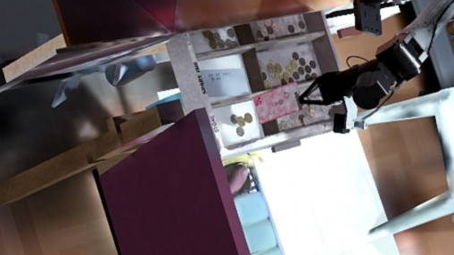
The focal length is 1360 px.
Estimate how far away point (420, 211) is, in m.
4.082
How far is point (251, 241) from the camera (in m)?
3.252
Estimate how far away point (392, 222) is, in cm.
415.7
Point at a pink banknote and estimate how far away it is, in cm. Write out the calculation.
Location: (266, 102)
Endpoints: (273, 89), (283, 116)
Size in pixels = √((283 - 273)² + (116 - 89)²) = 29 px
True size ≈ 6.5 cm
Depth = focal length × true size / size in pixels = 1360 × 6.5 / 29 = 304.8 cm
